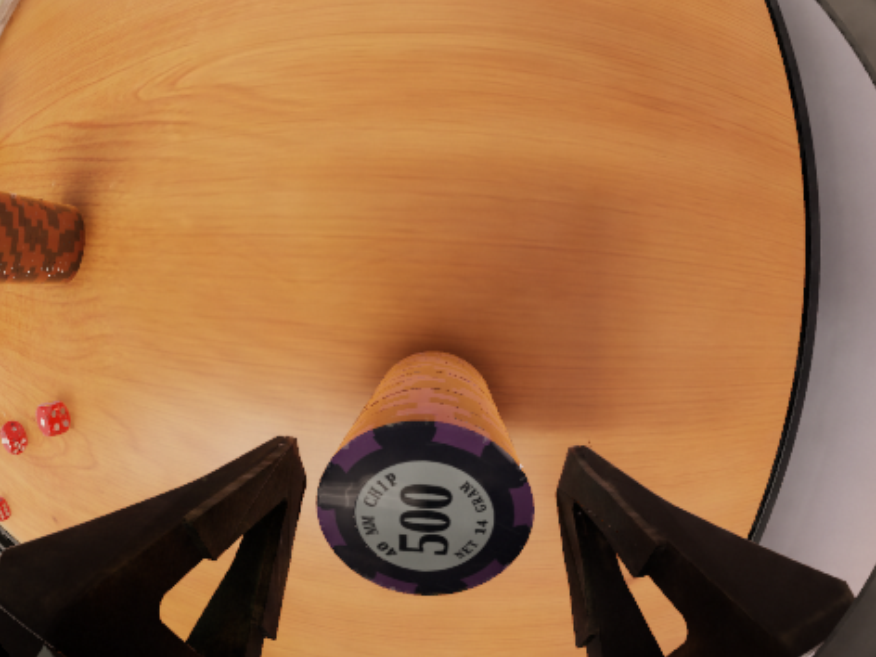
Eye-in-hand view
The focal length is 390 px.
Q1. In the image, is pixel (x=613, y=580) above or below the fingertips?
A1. Pixel (x=613, y=580) appears below the fingertips in the image.

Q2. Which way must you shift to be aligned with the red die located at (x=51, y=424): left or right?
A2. Left, I think.

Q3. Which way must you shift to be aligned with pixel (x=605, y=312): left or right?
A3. Right, I think.

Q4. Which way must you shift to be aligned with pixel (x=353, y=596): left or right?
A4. Left, I think.

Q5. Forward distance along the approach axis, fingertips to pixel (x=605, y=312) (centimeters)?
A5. Looks like 4.6 centimeters.

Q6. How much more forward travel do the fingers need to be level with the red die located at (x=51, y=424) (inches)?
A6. Something like 0.6 inches.

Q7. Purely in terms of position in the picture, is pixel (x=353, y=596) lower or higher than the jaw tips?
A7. In the picture, pixel (x=353, y=596) appears lower than the jaw tips.

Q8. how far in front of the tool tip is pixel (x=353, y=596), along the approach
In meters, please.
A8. I'd say 0.006 meters.

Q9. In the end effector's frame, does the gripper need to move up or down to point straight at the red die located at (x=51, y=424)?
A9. It's down.

